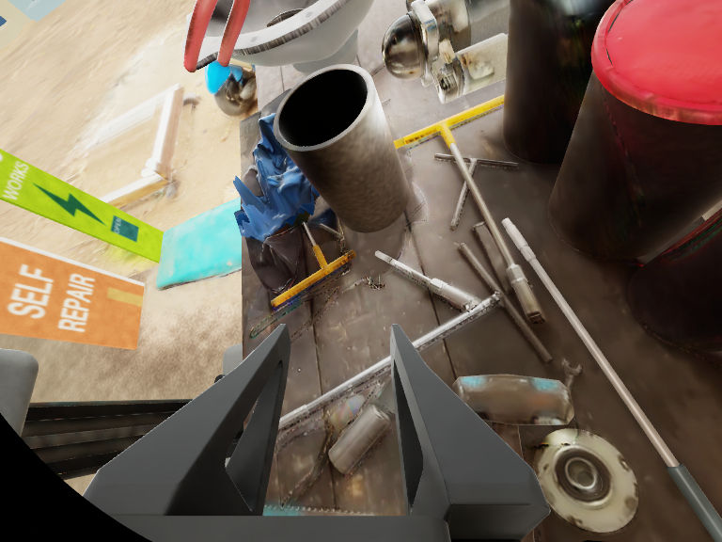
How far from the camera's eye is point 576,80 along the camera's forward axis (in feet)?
0.752

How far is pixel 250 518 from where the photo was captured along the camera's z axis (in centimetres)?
5.4

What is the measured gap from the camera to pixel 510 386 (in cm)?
23.4

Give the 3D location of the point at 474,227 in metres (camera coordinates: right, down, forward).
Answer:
(0.118, -0.046, 0.315)

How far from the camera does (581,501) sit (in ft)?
0.704

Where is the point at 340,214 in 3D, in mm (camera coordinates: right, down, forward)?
(-22, -63, 337)

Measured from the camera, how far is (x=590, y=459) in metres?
0.220

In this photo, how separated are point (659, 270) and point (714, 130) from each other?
10.6 cm

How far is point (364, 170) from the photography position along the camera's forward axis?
271 mm

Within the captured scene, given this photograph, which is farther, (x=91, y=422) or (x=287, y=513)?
(x=91, y=422)

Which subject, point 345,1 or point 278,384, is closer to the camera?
point 278,384

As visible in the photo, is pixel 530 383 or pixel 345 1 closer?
pixel 530 383

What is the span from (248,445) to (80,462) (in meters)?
0.515

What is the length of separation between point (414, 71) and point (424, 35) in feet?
0.144

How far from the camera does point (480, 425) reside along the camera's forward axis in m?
0.073

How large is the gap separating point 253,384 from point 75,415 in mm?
536

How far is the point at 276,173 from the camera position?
39.7cm

